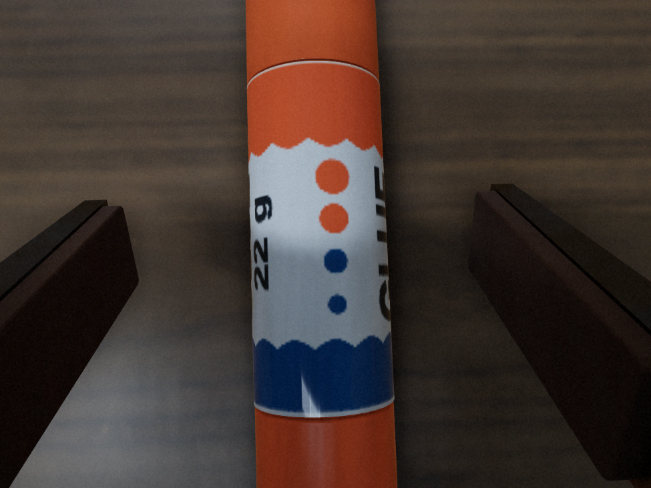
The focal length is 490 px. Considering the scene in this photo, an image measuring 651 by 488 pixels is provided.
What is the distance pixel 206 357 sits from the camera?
0.11m

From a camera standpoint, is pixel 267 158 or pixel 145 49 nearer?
pixel 267 158

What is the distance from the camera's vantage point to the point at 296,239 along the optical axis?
0.283 ft

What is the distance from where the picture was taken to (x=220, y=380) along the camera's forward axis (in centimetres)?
11.0

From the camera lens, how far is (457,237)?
114mm

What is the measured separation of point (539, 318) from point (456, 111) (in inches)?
2.71

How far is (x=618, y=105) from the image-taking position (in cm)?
11.7

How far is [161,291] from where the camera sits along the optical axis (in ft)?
0.37

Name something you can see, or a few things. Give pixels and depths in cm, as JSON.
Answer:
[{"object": "orange glue stick", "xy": [296, 335], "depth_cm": 8.5}]

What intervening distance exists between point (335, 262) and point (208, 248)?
0.130ft

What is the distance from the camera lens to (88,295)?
6.9cm

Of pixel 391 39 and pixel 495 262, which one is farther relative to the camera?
pixel 391 39

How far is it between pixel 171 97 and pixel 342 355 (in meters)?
0.07

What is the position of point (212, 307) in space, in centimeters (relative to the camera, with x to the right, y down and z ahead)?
(-2.6, 1.4, 11.2)

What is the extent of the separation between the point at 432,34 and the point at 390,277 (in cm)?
5.9

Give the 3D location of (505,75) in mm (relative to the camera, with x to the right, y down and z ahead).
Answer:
(43, -40, 117)

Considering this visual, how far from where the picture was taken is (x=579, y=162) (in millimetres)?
116
